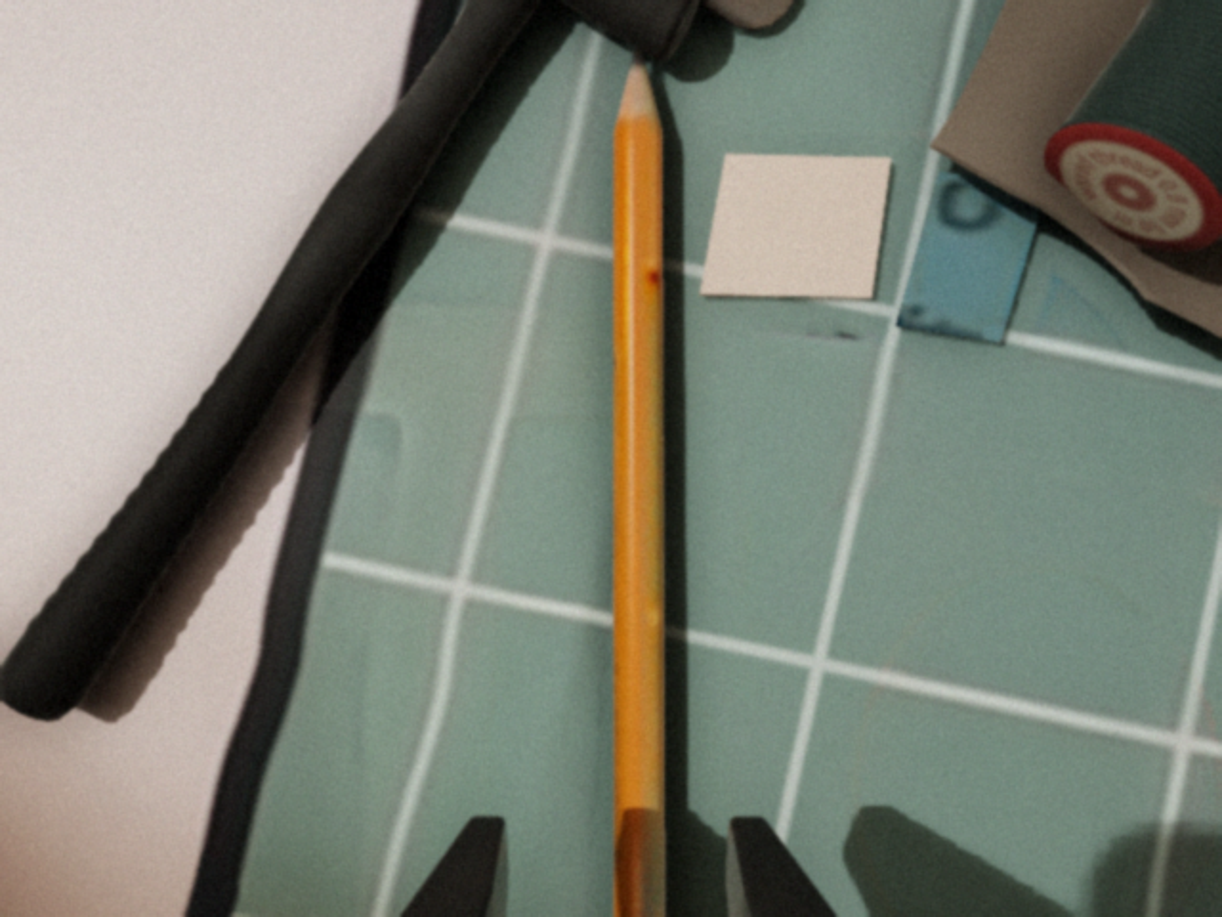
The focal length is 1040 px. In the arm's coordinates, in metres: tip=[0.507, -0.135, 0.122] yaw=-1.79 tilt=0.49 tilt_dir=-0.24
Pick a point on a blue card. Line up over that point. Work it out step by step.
Blue card: pixel (955, 256)
Where the gripper would land: (614, 790)
Offset right in the picture ~ 0.054 m
Offset up in the picture ~ 0.080 m
Picture right, in the arm's axes = (cos(yaw), sin(yaw)) = (cos(-1.79), sin(-1.79)) = (-0.217, -0.976)
Picture up, in the arm's axes = (-sin(yaw), cos(yaw)) = (0.976, -0.217)
Move = offset right * picture right + offset up * picture up = 0.054 * (-0.217, -0.976) + 0.080 * (0.976, -0.217) = (0.066, -0.070) m
New position = tip + move = (0.507, -0.135) + (0.066, -0.070) = (0.573, -0.205) m
Distance to move = sqrt(0.066**2 + (-0.070)**2) = 0.096 m
Lined up before the move (within 0.02 m)? 0.096 >= 0.02, so no
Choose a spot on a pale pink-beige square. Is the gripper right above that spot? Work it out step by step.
Pale pink-beige square: pixel (781, 247)
Where the gripper would land: (614, 790)
Offset right in the picture ~ 0.026 m
Offset up in the picture ~ 0.082 m
Picture right, in the arm's axes = (cos(yaw), sin(yaw)) = (cos(-1.79), sin(-1.79)) = (-0.217, -0.976)
Picture up, in the arm's axes = (-sin(yaw), cos(yaw)) = (0.976, -0.217)
Move = offset right * picture right + offset up * picture up = 0.026 * (-0.217, -0.976) + 0.082 * (0.976, -0.217) = (0.074, -0.043) m
New position = tip + move = (0.507, -0.135) + (0.074, -0.043) = (0.581, -0.178) m
Distance to move = sqrt(0.074**2 + (-0.043)**2) = 0.086 m
Lined up (within 0.02 m)? 0.086 >= 0.02, so no
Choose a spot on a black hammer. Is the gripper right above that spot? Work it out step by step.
Black hammer: pixel (279, 331)
Where the gripper would land: (614, 790)
Offset right in the picture ~ -0.049 m
Offset up in the picture ~ 0.067 m
Picture right, in the arm's axes = (cos(yaw), sin(yaw)) = (cos(-1.79), sin(-1.79)) = (-0.217, -0.976)
Picture up, in the arm's axes = (-sin(yaw), cos(yaw)) = (0.976, -0.217)
Move = offset right * picture right + offset up * picture up = -0.049 * (-0.217, -0.976) + 0.067 * (0.976, -0.217) = (0.076, 0.033) m
New position = tip + move = (0.507, -0.135) + (0.076, 0.033) = (0.583, -0.102) m
Distance to move = sqrt(0.076**2 + 0.033**2) = 0.083 m
Lined up (within 0.02 m)? 0.083 >= 0.02, so no
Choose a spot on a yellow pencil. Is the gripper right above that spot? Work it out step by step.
Yellow pencil: pixel (640, 170)
Where the gripper would land: (614, 790)
Offset right in the picture ~ 0.004 m
Offset up in the picture ~ 0.092 m
Picture right, in the arm's axes = (cos(yaw), sin(yaw)) = (cos(-1.79), sin(-1.79)) = (-0.217, -0.976)
Picture up, in the arm's axes = (-sin(yaw), cos(yaw)) = (0.976, -0.217)
Move = offset right * picture right + offset up * picture up = 0.004 * (-0.217, -0.976) + 0.092 * (0.976, -0.217) = (0.089, -0.024) m
New position = tip + move = (0.507, -0.135) + (0.089, -0.024) = (0.596, -0.159) m
Distance to move = sqrt(0.089**2 + (-0.024)**2) = 0.092 m
Lined up (within 0.02 m)? 0.092 >= 0.02, so no
